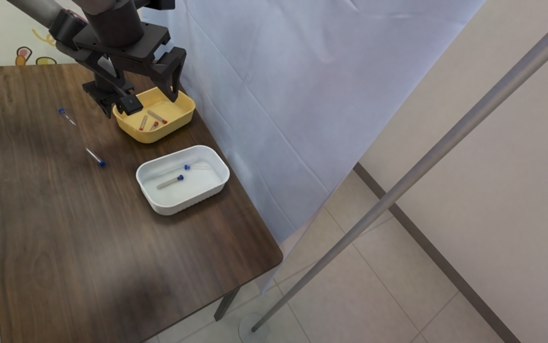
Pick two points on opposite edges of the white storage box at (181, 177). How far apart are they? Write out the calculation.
Physical span ≈ 24.8 cm
Endpoints: (144, 195), (220, 159)
Span in the image = √((220 − 144)² + (195 − 159)²) = 84 px
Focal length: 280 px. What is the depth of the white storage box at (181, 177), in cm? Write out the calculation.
Depth = focal length × physical span ÷ span in the image = 280 × 24.8 ÷ 84 = 82.7 cm
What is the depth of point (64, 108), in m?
0.906
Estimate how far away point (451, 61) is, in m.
1.561
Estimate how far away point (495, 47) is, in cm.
139.0
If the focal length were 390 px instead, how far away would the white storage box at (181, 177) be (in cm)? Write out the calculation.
Depth = focal length × physical span ÷ span in the image = 390 × 24.8 ÷ 84 = 115.1 cm
